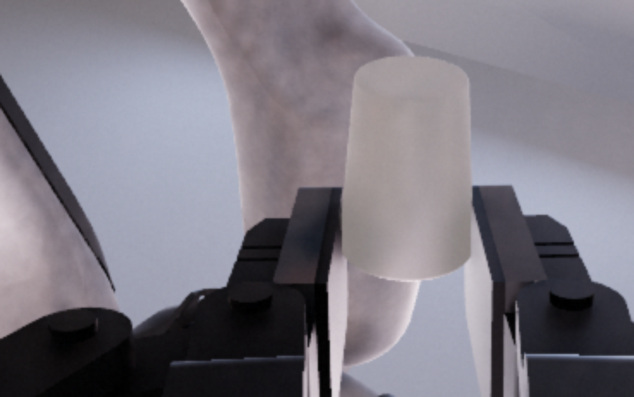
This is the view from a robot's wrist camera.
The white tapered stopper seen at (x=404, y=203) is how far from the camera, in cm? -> Roughly 14 centimeters.
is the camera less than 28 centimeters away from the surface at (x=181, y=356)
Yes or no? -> Yes.
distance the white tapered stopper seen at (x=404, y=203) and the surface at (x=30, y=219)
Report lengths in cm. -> Roughly 30 centimeters.
